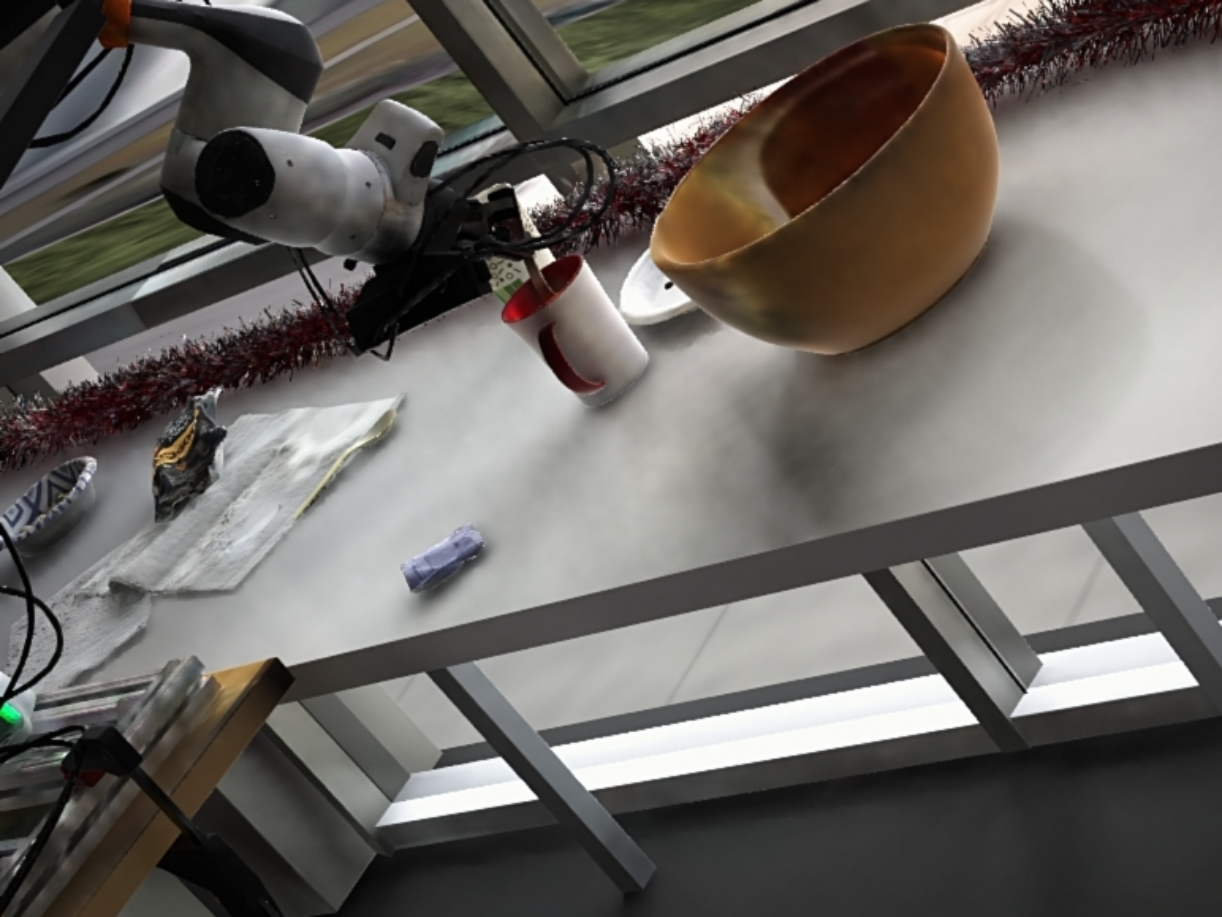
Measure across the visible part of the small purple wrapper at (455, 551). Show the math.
Physical span: about 7.3 cm
Edge pixels: (408, 582), (481, 535)
Span in the image = sqrt((481 - 408)^2 + (582 - 535)^2) = 87 px
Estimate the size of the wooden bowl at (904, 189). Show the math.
Physical span: about 27.0 cm
Edge pixels: (713, 316), (981, 93)
Span in the image = sqrt((981 - 713)^2 + (316 - 93)^2) = 349 px
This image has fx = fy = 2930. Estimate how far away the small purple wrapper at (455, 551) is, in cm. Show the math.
Depth = focal length * physical span / span in the image = 2930 * 7.3 / 87 = 245.9 cm
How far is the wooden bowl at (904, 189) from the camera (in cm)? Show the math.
Depth = focal length * physical span / span in the image = 2930 * 27.0 / 349 = 226.7 cm
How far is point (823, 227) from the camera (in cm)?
218.6
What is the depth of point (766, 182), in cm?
245.1
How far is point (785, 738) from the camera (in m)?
3.76
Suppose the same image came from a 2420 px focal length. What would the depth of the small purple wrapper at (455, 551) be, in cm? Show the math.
Depth = focal length * physical span / span in the image = 2420 * 7.3 / 87 = 203.1 cm
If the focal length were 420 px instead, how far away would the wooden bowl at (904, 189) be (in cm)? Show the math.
Depth = focal length * physical span / span in the image = 420 * 27.0 / 349 = 32.5 cm
